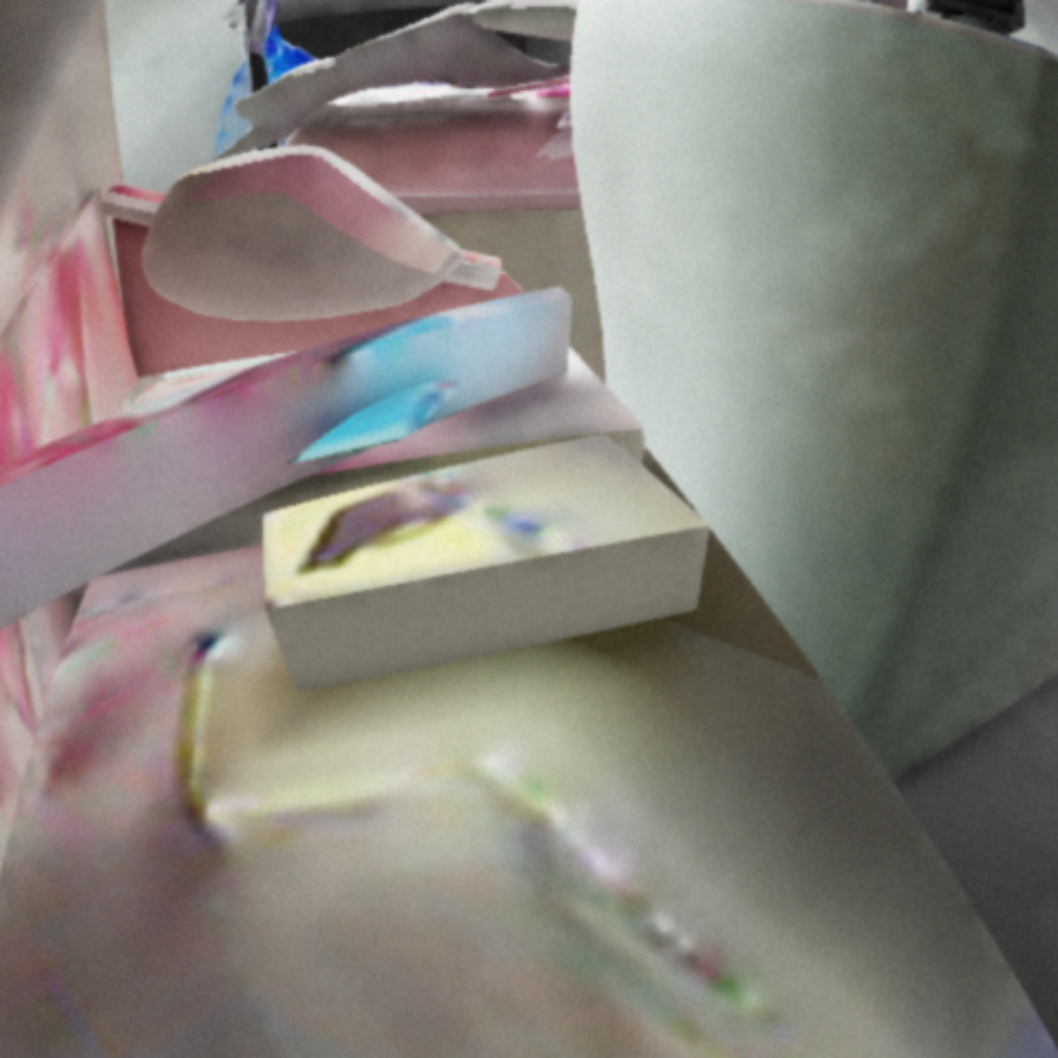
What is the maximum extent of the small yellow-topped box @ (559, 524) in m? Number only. 0.077
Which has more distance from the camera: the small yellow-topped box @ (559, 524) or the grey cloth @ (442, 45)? grey cloth
